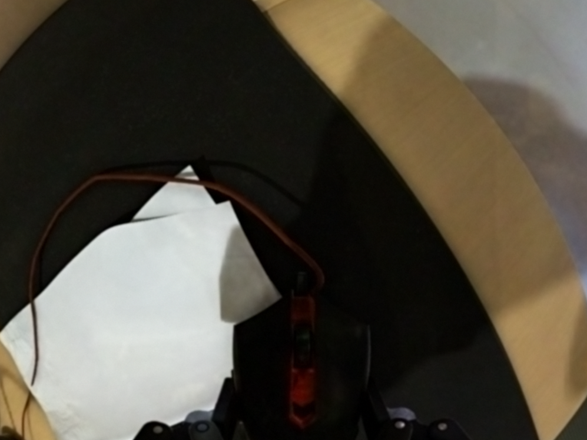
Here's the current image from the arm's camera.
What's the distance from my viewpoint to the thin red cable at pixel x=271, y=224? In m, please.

It's about 0.147 metres away.

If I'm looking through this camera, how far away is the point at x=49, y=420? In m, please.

I'd say 0.150 metres.

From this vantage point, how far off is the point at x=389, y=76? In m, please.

About 0.191 metres from the camera.

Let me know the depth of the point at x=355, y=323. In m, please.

That's 0.130 metres.

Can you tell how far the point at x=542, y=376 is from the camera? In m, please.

Depth: 0.167 metres.

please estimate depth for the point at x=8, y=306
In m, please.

Roughly 0.165 metres.

